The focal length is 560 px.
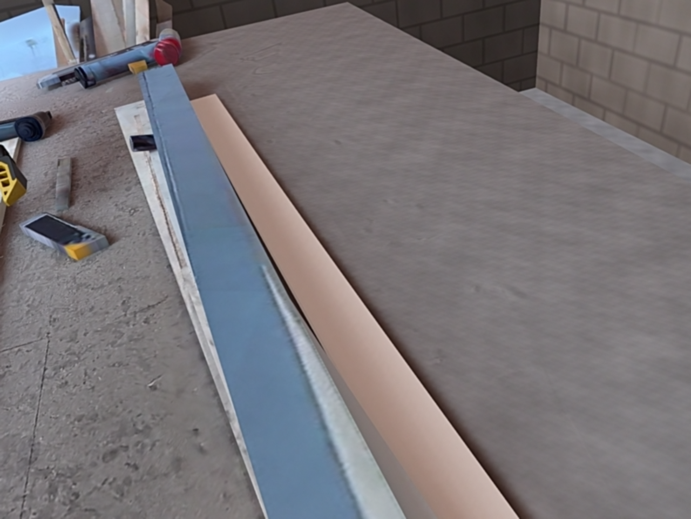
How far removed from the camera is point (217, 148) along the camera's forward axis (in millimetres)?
1041

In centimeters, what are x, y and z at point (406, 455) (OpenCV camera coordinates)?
(5.2, 16.5, 47.1)

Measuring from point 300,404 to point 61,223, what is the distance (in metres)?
0.62

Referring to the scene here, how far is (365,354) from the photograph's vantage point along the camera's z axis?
57.1 cm

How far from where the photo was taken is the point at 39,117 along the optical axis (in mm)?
1260

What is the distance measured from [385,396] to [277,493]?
16.3cm

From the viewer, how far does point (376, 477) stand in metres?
0.39

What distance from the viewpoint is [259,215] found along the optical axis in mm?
823

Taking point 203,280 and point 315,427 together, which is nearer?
point 315,427

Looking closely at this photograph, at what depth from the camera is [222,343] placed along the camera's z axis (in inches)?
20.49

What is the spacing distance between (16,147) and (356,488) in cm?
116.3

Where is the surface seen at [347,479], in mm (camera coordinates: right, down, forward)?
(2, 154, 391)

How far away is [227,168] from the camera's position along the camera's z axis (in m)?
0.97

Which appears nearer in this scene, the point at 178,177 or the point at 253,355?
the point at 253,355

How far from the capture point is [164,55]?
1.56 meters

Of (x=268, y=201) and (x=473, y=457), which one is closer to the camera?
(x=473, y=457)

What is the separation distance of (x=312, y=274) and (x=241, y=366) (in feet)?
0.71
